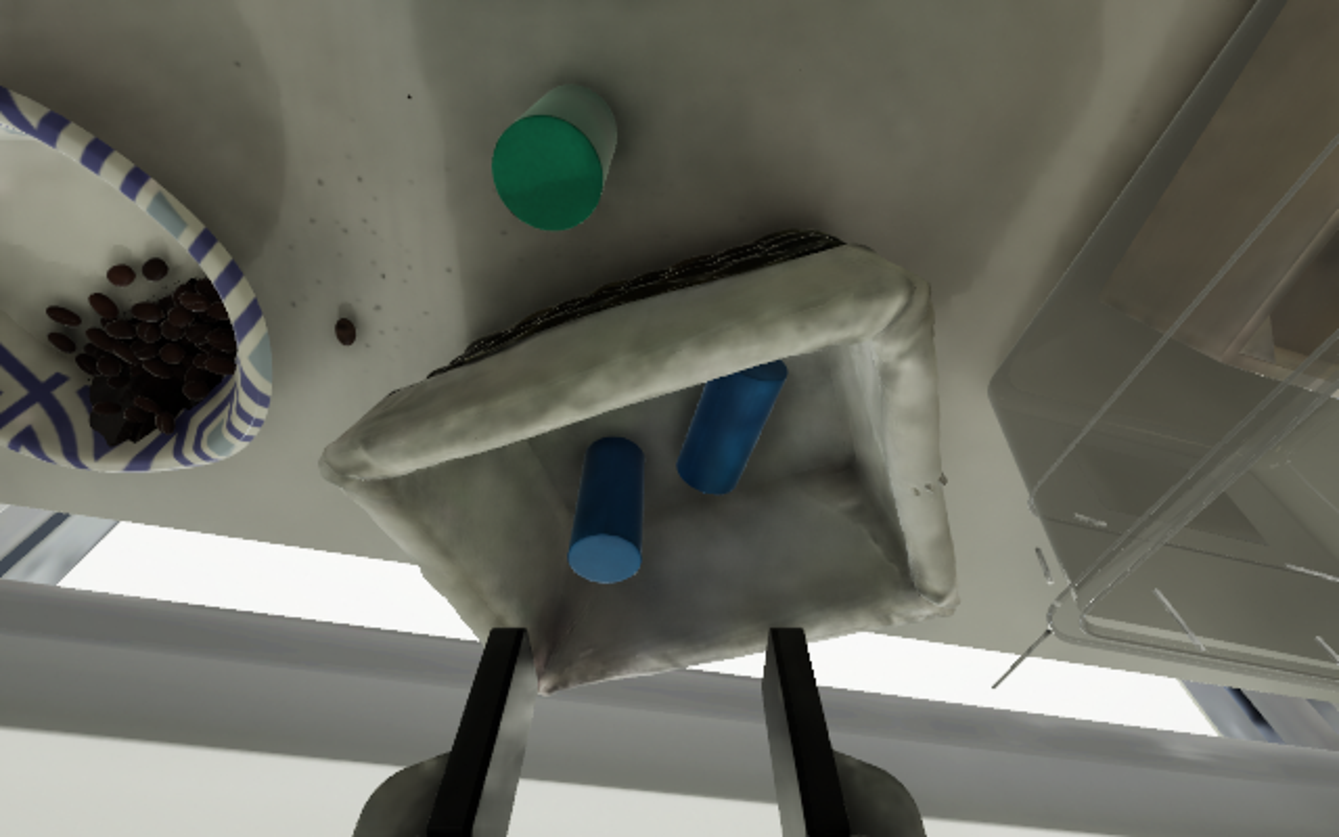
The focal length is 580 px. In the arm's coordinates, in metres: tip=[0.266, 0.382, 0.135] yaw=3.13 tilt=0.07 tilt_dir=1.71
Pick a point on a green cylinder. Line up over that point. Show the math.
Green cylinder: at (542, 157)
Where the gripper would land: (654, 337)
Error right in the picture: about -0.027 m
Error up in the picture: about 0.079 m
Picture right, in the arm's axes = (cos(yaw), sin(yaw)) = (cos(3.13), sin(3.13)) = (-1.000, 0.012)
Picture up, in the arm's axes = (-sin(yaw), cos(yaw)) = (-0.012, -1.000)
Move = error right * picture right + error up * picture up = -0.027 * (-1.000, 0.012) + 0.079 * (-0.012, -1.000) = (0.026, -0.079) m
New position = tip + move = (0.266, 0.382) + (0.026, -0.079) = (0.292, 0.303) m
Distance to move = sqrt(0.026^2 + (-0.079)^2) = 0.083 m
Lined up before moving (within 0.02 m)? 0.083 >= 0.02, so no
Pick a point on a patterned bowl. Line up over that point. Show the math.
Patterned bowl: at (99, 204)
Where the gripper would land: (654, 337)
Error right in the picture: about -0.201 m
Error up in the picture: about 0.052 m
Picture right, in the arm's axes = (cos(yaw), sin(yaw)) = (cos(3.13), sin(3.13)) = (-1.000, 0.012)
Picture up, in the arm's axes = (-sin(yaw), cos(yaw)) = (-0.012, -1.000)
Move = error right * picture right + error up * picture up = -0.201 * (-1.000, 0.012) + 0.052 * (-0.012, -1.000) = (0.200, -0.054) m
New position = tip + move = (0.266, 0.382) + (0.200, -0.054) = (0.466, 0.328) m
Distance to move = sqrt(0.200^2 + (-0.054)^2) = 0.207 m
Lined up before moving (within 0.02 m)? 0.207 >= 0.02, so no
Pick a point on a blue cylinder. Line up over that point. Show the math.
Blue cylinder: at (614, 557)
Where the gripper would land: (654, 337)
Error right in the picture: about -0.016 m
Error up in the picture: about -0.063 m
Picture right, in the arm's axes = (cos(yaw), sin(yaw)) = (cos(3.13), sin(3.13)) = (-1.000, 0.012)
Picture up, in the arm's axes = (-sin(yaw), cos(yaw)) = (-0.012, -1.000)
Move = error right * picture right + error up * picture up = -0.016 * (-1.000, 0.012) + (-0.063) * (-0.012, -1.000) = (0.017, 0.063) m
New position = tip + move = (0.266, 0.382) + (0.017, 0.063) = (0.283, 0.445) m
Distance to move = sqrt(0.017^2 + 0.063^2) = 0.065 m
Lined up before moving (within 0.02 m)? 0.065 >= 0.02, so no
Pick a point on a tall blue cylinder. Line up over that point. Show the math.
Tall blue cylinder: at (720, 438)
Where the gripper would land: (654, 337)
Error right in the picture: about 0.025 m
Error up in the picture: about -0.031 m
Picture right, in the arm's axes = (cos(yaw), sin(yaw)) = (cos(3.13), sin(3.13)) = (-1.000, 0.012)
Picture up, in the arm's axes = (-sin(yaw), cos(yaw)) = (-0.012, -1.000)
Move = error right * picture right + error up * picture up = 0.025 * (-1.000, 0.012) + (-0.031) * (-0.012, -1.000) = (-0.025, 0.031) m
New position = tip + move = (0.266, 0.382) + (-0.025, 0.031) = (0.241, 0.413) m
Distance to move = sqrt((-0.025)^2 + 0.031^2) = 0.040 m
Lined up before moving (within 0.02 m)? 0.040 >= 0.02, so no
